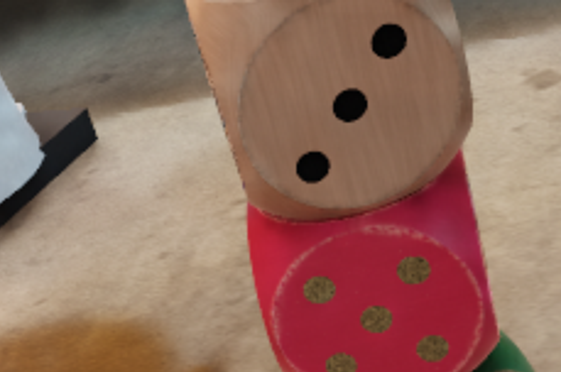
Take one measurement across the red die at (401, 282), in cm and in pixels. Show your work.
True span ≈ 5.0 cm
Endpoints: (262, 317), (485, 262)
Span in pixels = √((485 - 262)² + (317 - 262)²) = 230 px
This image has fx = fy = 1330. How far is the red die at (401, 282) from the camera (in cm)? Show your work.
Distance = focal length · true span / span in pixels = 1330 · 5.0 / 230 = 28.9 cm
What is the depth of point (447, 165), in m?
0.283
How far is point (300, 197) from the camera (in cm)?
27.6
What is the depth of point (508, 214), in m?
0.563
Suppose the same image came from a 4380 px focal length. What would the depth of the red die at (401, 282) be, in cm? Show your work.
Distance = focal length · true span / span in pixels = 4380 · 5.0 / 230 = 95.2 cm
